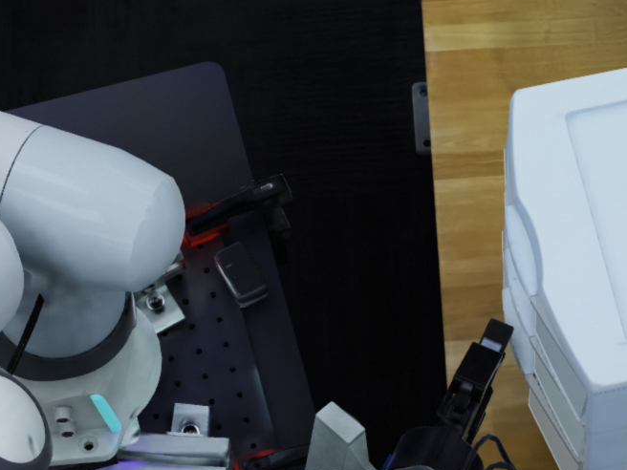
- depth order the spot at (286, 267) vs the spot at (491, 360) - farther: the spot at (286, 267)
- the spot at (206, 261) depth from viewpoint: 280 centimetres
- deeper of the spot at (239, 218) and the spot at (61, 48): the spot at (61, 48)
